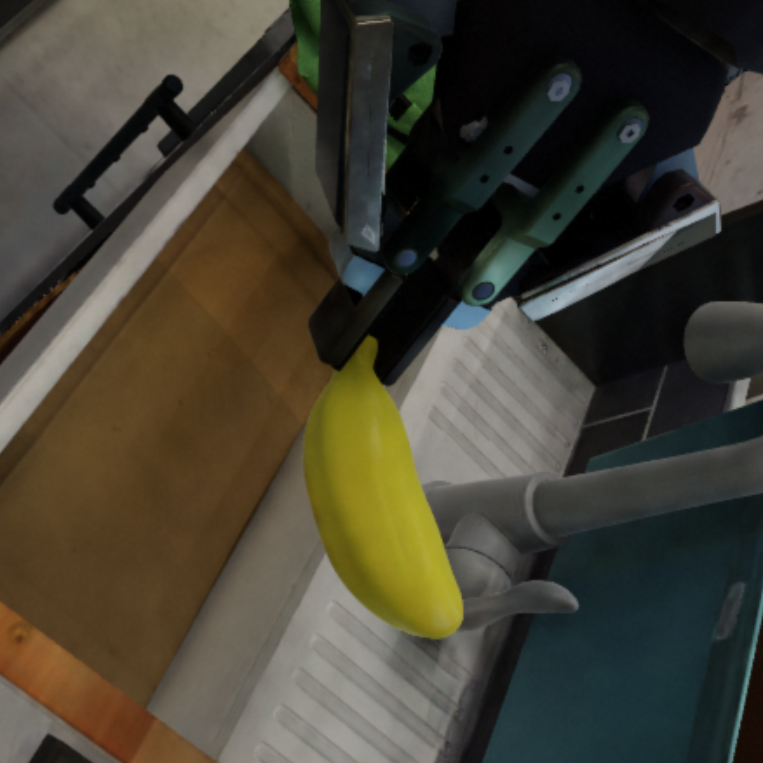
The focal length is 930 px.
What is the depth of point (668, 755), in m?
0.33
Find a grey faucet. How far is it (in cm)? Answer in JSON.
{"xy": [730, 328], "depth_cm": 40.7}
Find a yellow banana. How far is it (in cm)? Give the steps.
Position in the image: (385, 551)
Endpoints: (329, 381), (413, 635)
Apparent size = √((413 − 329)² + (635 − 381)²) = 268 px
Real size ≈ 8.0 cm
Depth = focal length × real size / apparent size = 930 × 8.0 / 268 = 27.8 cm
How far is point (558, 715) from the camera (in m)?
0.38
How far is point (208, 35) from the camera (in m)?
1.26
